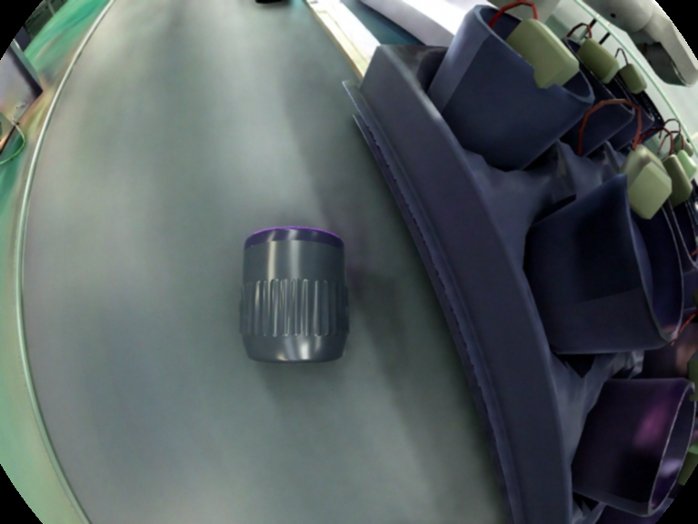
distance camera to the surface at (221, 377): 15.7 centimetres.
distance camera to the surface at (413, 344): 18.1 centimetres.
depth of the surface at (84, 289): 15.2 centimetres.
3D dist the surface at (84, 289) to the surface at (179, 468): 15.8 centimetres.
